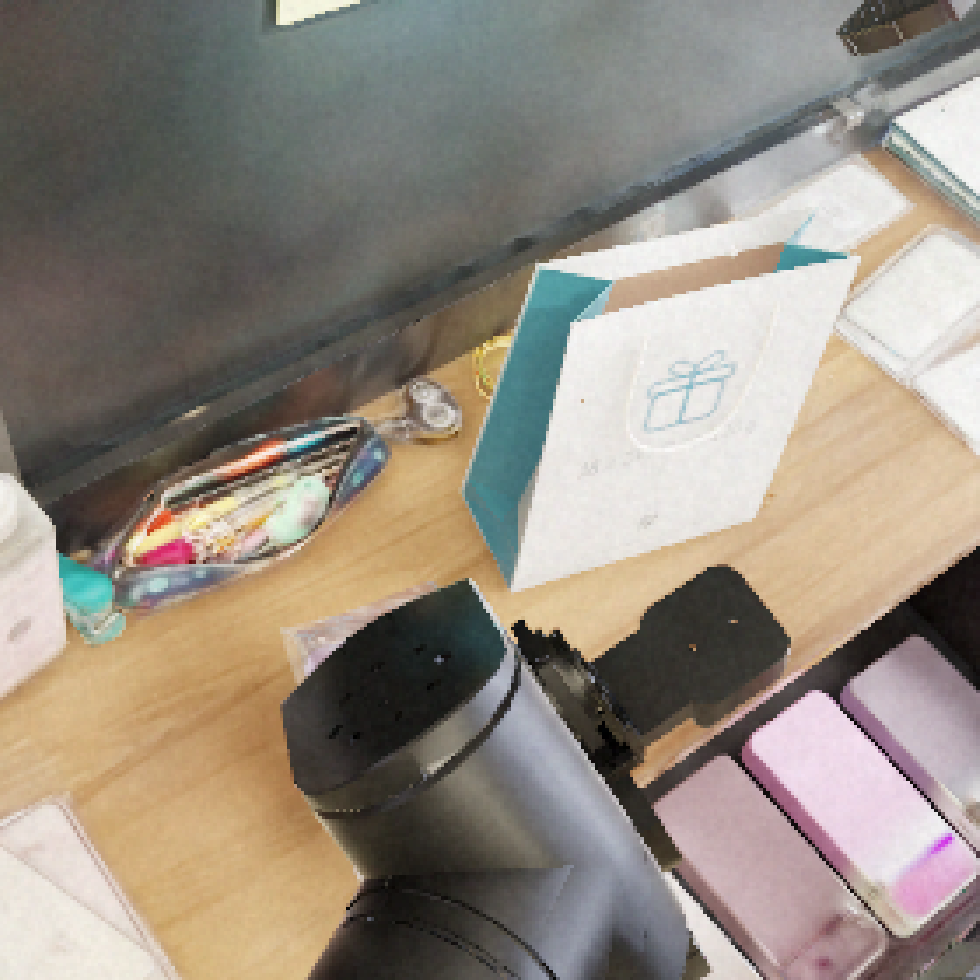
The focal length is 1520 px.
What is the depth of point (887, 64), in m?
1.265
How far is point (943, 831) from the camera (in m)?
1.030
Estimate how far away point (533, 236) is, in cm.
110.2
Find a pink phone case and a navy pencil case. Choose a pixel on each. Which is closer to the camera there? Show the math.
Pink phone case: pixel (831, 757), depth: about 105.6 cm
Navy pencil case: pixel (204, 575), depth: about 92.4 cm
Compare the depths: 92.4 < 105.6
Answer: navy pencil case
